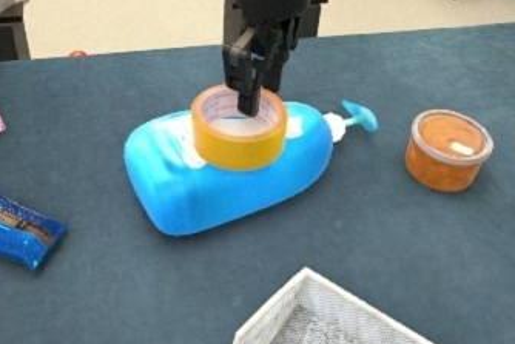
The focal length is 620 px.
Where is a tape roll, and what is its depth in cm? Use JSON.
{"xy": [236, 159], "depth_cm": 61.0}
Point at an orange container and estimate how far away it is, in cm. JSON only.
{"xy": [415, 164], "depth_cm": 72.8}
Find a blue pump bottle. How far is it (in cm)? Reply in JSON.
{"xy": [179, 198], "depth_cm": 59.9}
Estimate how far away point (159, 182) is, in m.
0.605
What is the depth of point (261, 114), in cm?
67.5
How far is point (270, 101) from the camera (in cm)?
65.4
